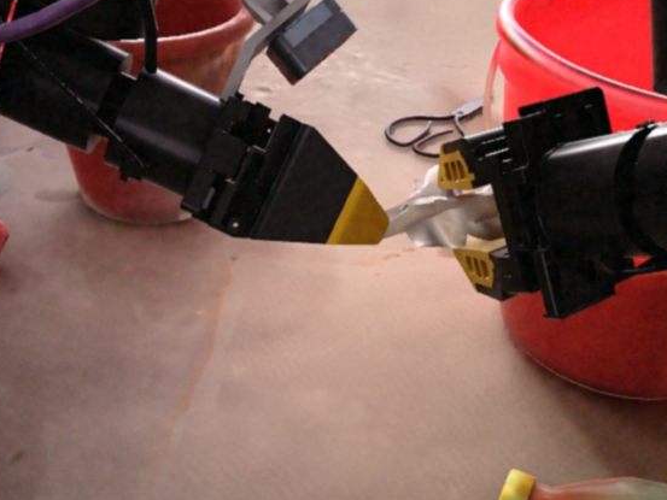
Measured from the camera, the farther of the black shears @ 457,116 and pixel 491,172 is the black shears @ 457,116.
Pixel 214,139 sits 382 millimeters from the camera.
The distance from pixel 129,27 to the black shears @ 457,116 is 740 millimeters.
